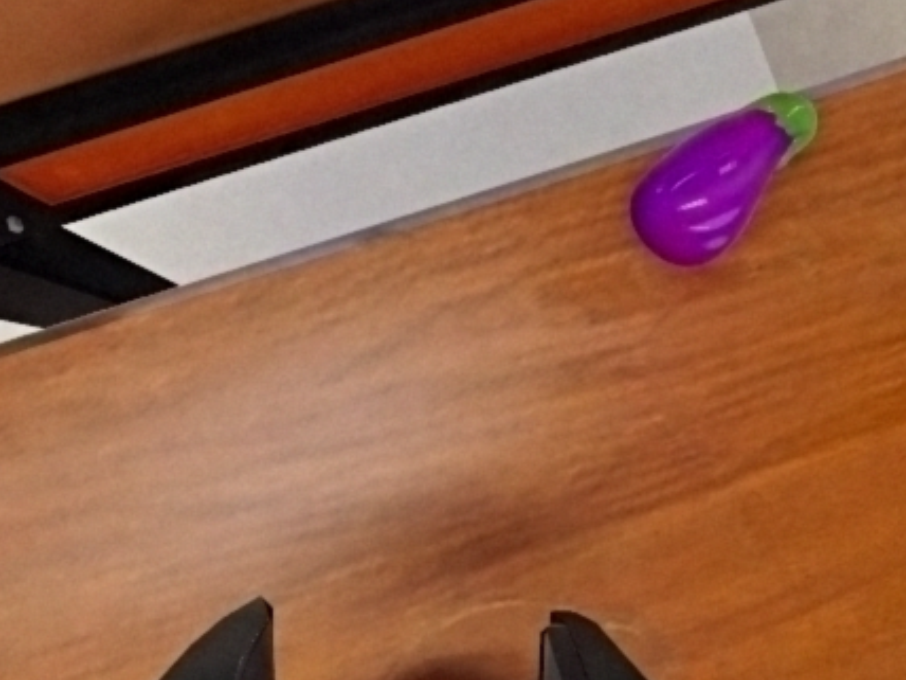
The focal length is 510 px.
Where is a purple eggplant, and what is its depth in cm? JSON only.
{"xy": [712, 172], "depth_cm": 16.8}
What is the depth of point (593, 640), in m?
0.092
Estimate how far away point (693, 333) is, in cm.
18.8
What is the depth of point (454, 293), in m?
0.187
